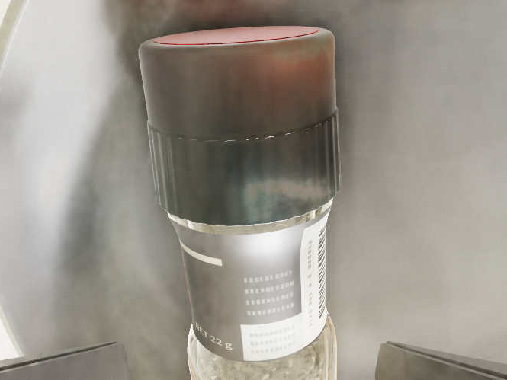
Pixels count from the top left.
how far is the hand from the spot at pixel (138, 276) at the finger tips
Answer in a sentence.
The distance from the fingertips to the spot at pixel (138, 276) is 0.057 meters.
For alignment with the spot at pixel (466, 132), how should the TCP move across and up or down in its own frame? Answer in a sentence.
To center the spot at pixel (466, 132) on the tool axis, the gripper moves 0.058 meters right and 0.037 meters up.
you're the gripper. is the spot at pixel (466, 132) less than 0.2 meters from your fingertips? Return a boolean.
true
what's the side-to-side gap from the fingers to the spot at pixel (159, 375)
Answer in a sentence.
Laterally, the spot at pixel (159, 375) lies away from the gripper tips by 0.033 meters left.
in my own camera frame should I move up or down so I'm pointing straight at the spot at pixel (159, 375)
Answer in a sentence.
Judging by the wrist camera, the tool tip reaches alignment with the spot at pixel (159, 375) by moving down.
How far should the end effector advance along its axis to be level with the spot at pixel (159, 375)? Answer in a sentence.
Projected onto the approach axis, the distance from the fingertips to the spot at pixel (159, 375) comes to 0.030 meters.
